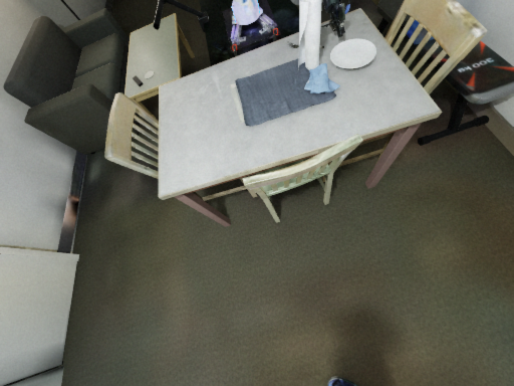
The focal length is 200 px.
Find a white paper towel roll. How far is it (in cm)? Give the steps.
Position in the image: (308, 20)
Edges: (299, 34), (320, 35)
Size in pixels = √((320 − 299)² + (35 − 34)²) = 21 px
Physical size ≈ 8.6 cm
Distance = focal length × physical size / size in pixels = 200 × 8.6 / 21 = 81.9 cm
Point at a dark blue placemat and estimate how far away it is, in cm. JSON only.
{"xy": [258, 99], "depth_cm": 100.6}
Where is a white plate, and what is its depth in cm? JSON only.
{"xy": [359, 48], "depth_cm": 96.4}
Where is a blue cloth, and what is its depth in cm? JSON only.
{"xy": [316, 75], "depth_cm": 93.6}
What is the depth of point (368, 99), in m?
0.86
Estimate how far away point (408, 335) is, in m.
1.13
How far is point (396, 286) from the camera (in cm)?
122.1
